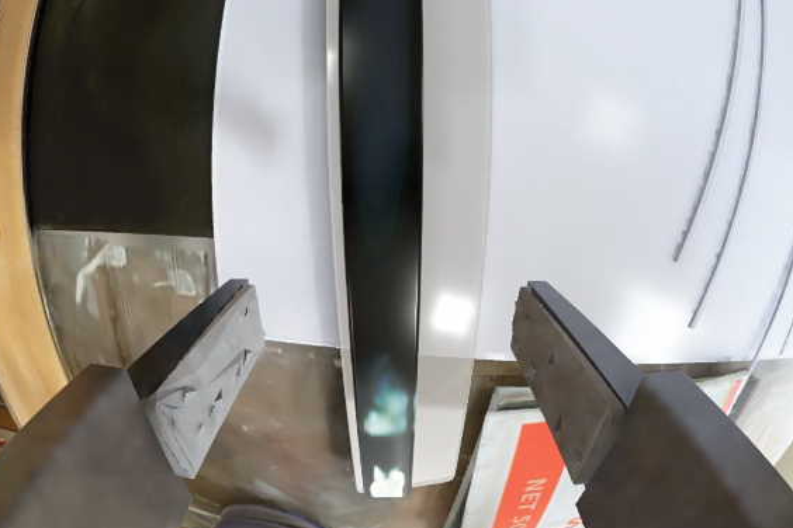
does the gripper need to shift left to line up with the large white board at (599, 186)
No.
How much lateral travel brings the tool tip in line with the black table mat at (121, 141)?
Relative to the jaws, the side-to-side position of the black table mat at (121, 141) is 11.7 cm left.
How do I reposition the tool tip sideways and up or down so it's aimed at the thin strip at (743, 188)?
Lining up the fingers on the thin strip at (743, 188) means moving them 18.2 cm right and 3.7 cm up.
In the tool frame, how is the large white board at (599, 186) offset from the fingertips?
In the tool frame, the offset from the fingertips to the large white board at (599, 186) is 8.3 cm right, 2.4 cm up and 6.3 cm forward.
